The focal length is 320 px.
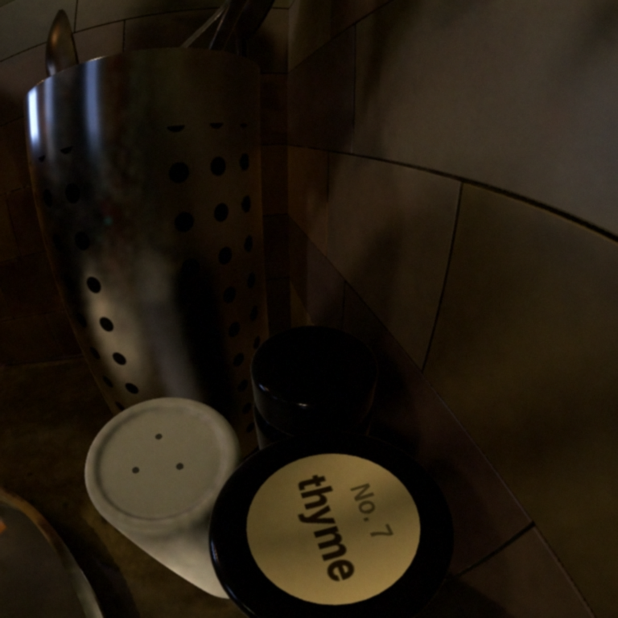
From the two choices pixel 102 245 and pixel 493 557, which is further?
pixel 102 245

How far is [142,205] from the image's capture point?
7.8 centimetres

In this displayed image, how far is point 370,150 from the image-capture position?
0.286ft

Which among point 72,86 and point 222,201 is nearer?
point 72,86

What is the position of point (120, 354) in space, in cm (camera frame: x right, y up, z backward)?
(-6.8, -1.6, -9.9)

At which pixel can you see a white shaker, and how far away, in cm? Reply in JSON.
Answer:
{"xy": [158, 440], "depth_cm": 6.3}

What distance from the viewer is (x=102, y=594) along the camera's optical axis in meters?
0.077

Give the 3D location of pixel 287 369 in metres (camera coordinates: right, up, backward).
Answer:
(-0.006, -0.016, -0.083)

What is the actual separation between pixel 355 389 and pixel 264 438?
33 millimetres

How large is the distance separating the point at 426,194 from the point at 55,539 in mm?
190

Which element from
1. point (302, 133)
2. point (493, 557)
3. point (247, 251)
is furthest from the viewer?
point (302, 133)

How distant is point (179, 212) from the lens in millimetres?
85

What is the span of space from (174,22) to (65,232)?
159mm

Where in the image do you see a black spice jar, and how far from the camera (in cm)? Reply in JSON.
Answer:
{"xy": [356, 534], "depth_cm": 4.5}

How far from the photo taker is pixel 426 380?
0.253ft

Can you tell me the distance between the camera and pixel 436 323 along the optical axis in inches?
2.76

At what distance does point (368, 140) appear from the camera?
0.087 meters

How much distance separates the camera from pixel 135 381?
0.106m

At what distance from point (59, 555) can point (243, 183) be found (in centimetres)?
17.2
